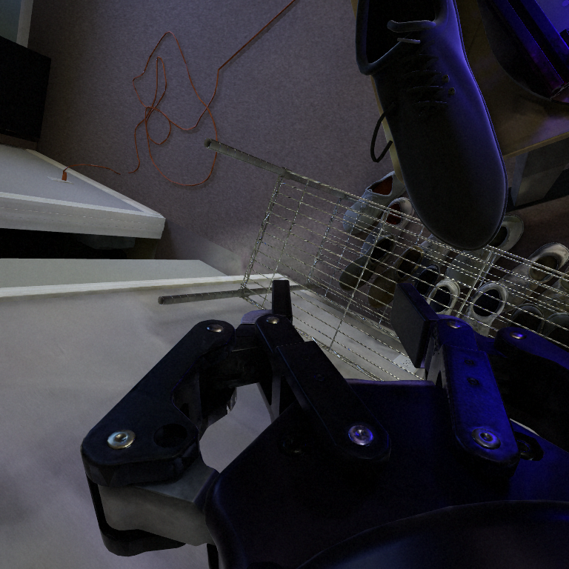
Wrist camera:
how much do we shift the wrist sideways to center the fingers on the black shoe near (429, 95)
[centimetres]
It comes to 11 centimetres to the right.
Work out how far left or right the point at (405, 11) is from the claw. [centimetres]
Maybe 11 centimetres to the right.
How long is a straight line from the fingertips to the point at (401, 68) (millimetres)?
Roughly 270 millimetres.
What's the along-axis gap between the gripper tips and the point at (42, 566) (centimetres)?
It's 7 centimetres.
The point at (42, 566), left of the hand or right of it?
For the point at (42, 566), it's left.
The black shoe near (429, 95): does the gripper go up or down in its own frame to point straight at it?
You'd move up.
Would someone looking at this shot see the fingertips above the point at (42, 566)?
Yes.
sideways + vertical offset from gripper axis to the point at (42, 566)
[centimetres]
Move the gripper 26 centimetres to the left and 31 centimetres down.
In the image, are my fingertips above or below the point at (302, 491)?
The fingertips appear above the point at (302, 491) in the image.
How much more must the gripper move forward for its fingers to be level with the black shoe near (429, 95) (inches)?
Around 8 inches to go.
